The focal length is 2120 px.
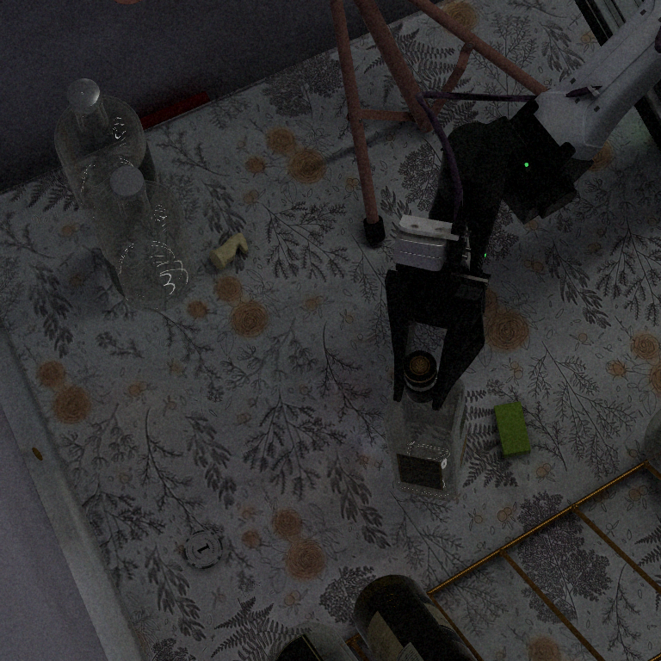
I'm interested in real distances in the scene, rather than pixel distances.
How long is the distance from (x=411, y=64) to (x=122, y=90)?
0.313 metres

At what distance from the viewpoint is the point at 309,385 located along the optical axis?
2.167 metres

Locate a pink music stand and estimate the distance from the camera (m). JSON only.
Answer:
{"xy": [373, 18], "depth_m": 2.088}

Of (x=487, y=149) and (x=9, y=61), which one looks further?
(x=9, y=61)

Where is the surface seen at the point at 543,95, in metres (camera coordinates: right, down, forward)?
(0.187, -0.207, 1.863)

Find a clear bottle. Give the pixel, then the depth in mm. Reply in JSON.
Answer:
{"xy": [134, 250], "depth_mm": 2065}

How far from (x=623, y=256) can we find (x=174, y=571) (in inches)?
22.23

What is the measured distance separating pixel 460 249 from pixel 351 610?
1.599ft

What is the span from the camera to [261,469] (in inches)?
84.16

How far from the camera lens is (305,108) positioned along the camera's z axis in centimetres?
227.7

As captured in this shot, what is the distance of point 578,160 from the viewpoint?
1867mm

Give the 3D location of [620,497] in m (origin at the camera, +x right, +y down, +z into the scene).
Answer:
(0.288, 0.166, 2.109)

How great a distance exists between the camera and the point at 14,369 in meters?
2.200

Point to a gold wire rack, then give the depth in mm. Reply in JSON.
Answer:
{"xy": [598, 491], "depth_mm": 2095}

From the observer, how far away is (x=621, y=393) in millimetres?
2146

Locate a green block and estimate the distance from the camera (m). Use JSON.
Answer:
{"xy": [515, 437], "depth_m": 2.123}

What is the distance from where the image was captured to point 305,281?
7.240ft

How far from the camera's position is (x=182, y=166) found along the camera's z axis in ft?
7.415

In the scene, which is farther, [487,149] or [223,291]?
[223,291]

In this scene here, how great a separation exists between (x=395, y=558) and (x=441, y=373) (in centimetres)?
33.1

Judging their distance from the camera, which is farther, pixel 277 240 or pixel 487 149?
pixel 277 240
